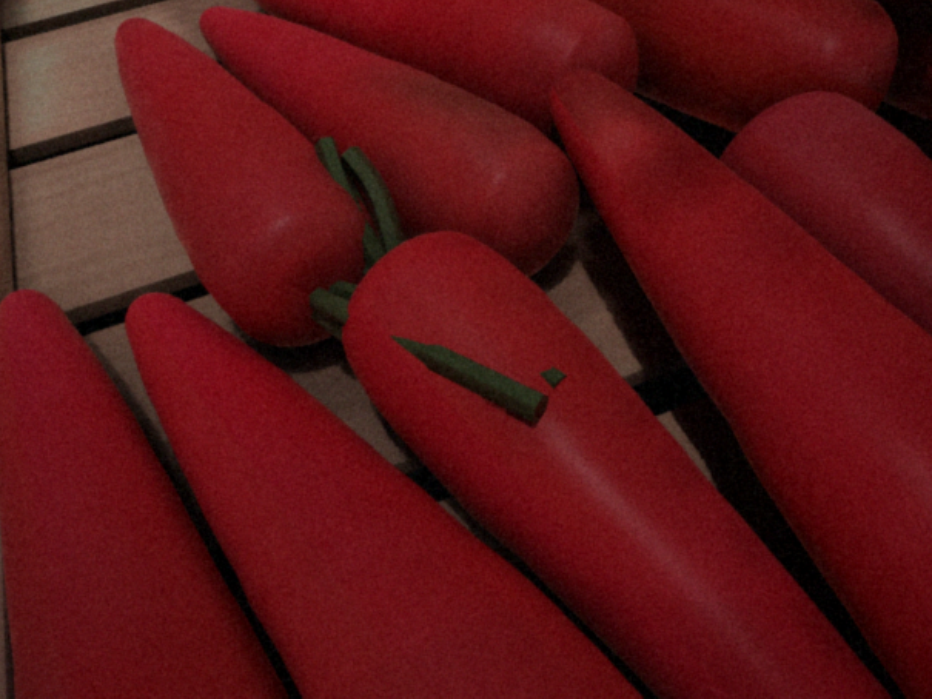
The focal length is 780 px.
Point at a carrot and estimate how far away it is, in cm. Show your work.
Pixel: (293, 519)
Edge pixels: (269, 638), (408, 476)
Apparent size = sqrt((408 - 269)**2 + (638 - 476)**2) = 213 px
Actual size ~ 3.2 cm
Depth = focal length * actual size / apparent size = 780 * 3.2 / 213 = 11.7 cm
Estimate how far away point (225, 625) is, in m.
0.116
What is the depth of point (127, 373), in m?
0.178
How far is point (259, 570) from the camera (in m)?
0.118
